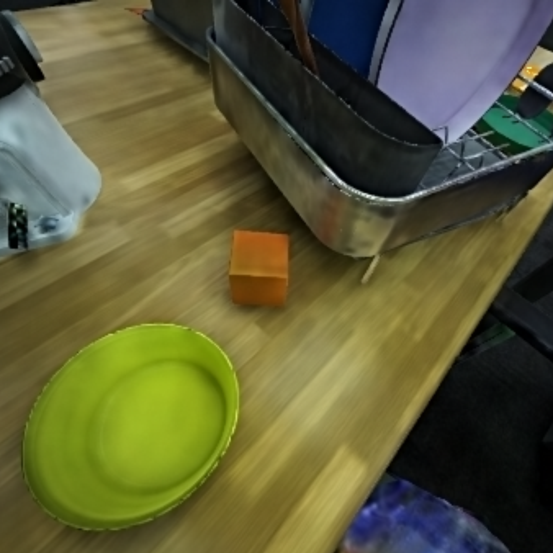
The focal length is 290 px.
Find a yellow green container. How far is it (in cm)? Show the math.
Pixel: (115, 462)
Endpoints: (65, 363), (194, 492)
Size in pixels = √((194 - 65)² + (492 - 363)²) = 182 px
True size ≈ 12.2 cm
Depth = focal length × true size / size in pixels = 290 × 12.2 / 182 = 19.4 cm
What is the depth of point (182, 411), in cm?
23.4
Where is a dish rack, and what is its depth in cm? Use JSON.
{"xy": [480, 190], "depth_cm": 27.5}
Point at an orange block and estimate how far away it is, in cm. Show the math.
Pixel: (265, 257)
Endpoints: (258, 232), (258, 303)
Size in pixels = 303 - 232 = 71 px
True size ≈ 6.8 cm
Depth = focal length × true size / size in pixels = 290 × 6.8 / 71 = 27.8 cm
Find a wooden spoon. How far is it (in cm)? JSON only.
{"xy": [296, 26], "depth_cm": 19.9}
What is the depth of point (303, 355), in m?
0.274
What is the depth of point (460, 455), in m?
0.951
